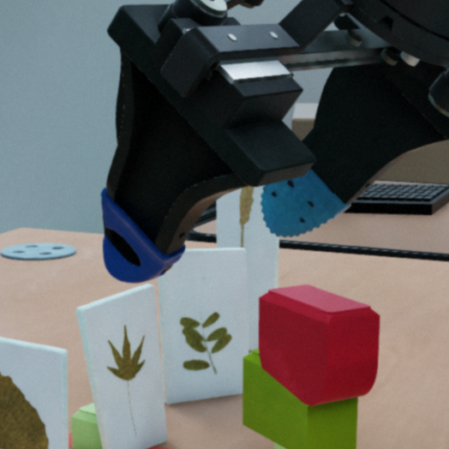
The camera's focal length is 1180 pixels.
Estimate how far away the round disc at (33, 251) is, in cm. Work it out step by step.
True span ≈ 7.8 cm
Edges: (1, 251), (76, 251)
Span in pixels = 76 - 1 = 75 px
Depth = focal length * true span / span in pixels = 1180 * 7.8 / 75 = 122.7 cm
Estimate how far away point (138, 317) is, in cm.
66.4
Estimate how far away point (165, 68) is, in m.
0.300
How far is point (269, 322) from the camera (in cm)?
62.2
